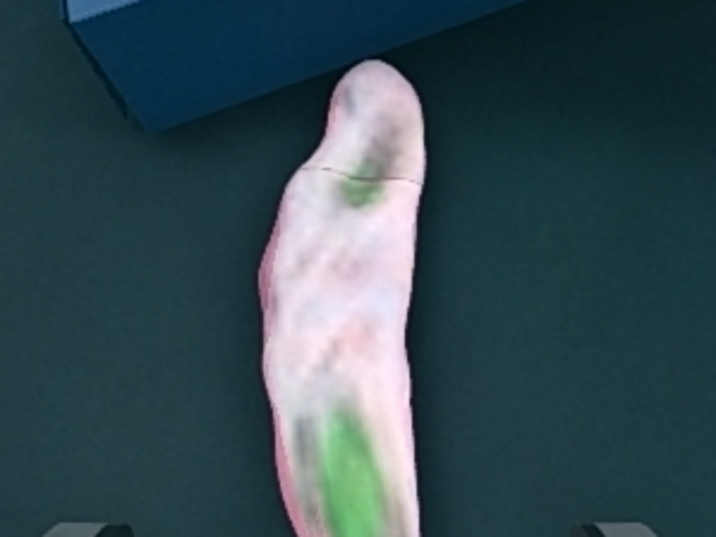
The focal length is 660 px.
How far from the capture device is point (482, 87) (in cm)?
14.9

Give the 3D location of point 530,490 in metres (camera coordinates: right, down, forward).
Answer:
(0.031, 0.038, 0.123)

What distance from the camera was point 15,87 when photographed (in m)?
0.151

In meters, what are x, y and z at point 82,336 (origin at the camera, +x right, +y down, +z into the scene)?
(-0.053, 0.012, 0.133)

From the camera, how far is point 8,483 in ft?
0.410

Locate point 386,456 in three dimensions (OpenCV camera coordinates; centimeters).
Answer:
(0.5, 2.9, 11.2)

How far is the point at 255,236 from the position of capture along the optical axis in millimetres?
139

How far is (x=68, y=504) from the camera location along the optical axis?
0.124 meters

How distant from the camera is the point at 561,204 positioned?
0.139 meters

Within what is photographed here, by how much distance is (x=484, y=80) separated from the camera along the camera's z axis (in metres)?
0.150

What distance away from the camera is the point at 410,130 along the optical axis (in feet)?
0.434

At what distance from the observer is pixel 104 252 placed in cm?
13.8
